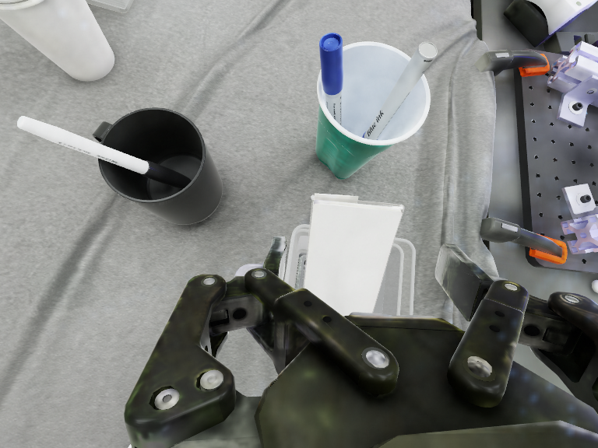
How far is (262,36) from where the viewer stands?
382mm

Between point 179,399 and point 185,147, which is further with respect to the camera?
point 185,147

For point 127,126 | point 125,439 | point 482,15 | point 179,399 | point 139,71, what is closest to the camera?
point 179,399

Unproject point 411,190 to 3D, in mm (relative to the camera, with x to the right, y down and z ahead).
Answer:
(140, -42, 356)

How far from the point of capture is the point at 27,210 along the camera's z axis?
309 millimetres

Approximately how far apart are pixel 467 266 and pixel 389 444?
112mm

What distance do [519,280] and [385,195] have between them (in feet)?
0.623

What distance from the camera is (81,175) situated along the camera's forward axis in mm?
323

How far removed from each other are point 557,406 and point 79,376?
36.4 cm

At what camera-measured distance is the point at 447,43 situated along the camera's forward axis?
40.1cm

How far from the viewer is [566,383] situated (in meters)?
0.101

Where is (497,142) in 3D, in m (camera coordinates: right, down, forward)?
(0.266, -0.109, 0.382)

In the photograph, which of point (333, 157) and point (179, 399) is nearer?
point (179, 399)

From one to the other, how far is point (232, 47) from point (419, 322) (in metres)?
0.397

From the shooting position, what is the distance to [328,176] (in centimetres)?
34.3

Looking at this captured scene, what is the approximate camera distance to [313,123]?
0.362m

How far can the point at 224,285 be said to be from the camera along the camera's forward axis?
0.109 m
